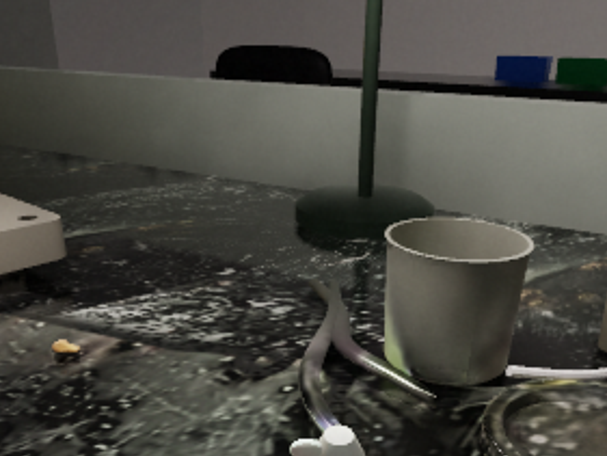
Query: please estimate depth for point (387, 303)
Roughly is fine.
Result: around 25 cm
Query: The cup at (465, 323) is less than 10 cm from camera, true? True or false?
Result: false
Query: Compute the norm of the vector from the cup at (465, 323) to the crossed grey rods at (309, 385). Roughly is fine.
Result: around 6 cm
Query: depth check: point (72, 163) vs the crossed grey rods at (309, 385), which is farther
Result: point (72, 163)
